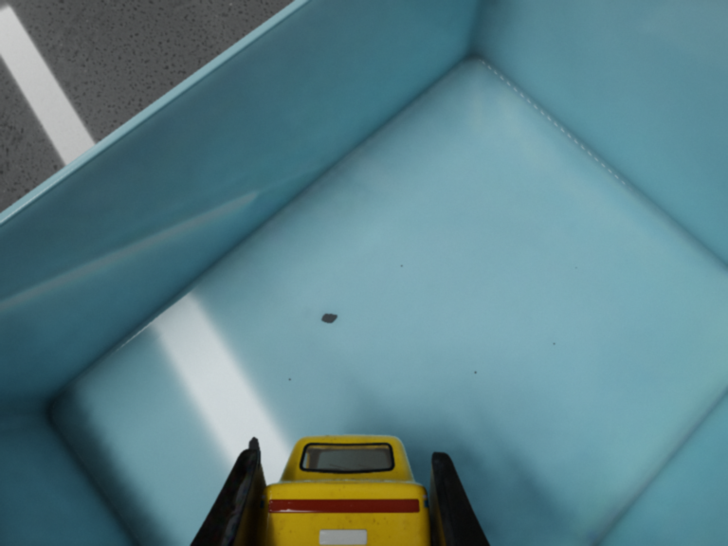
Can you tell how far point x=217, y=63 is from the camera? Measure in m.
Maybe 0.134 m.
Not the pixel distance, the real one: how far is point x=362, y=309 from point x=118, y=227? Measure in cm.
Best guess: 11.2 cm.
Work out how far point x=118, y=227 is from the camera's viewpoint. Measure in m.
0.154 m, roughly.
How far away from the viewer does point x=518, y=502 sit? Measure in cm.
It's 19.1 cm away.
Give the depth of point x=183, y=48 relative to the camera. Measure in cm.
Looks like 25.7 cm.
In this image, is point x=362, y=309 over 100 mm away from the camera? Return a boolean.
True
